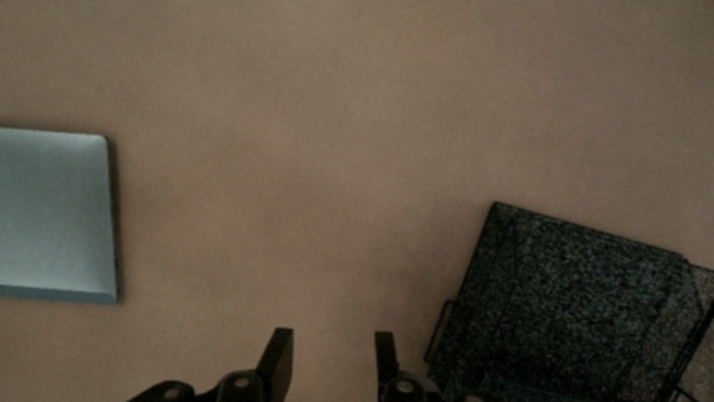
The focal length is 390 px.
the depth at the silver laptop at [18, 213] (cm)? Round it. 46 cm
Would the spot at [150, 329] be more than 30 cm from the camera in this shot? yep
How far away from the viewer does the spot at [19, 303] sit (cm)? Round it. 50 cm
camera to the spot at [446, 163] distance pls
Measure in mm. 470 mm
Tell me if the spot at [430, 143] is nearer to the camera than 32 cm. nope
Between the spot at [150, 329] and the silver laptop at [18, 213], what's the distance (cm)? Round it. 21 cm
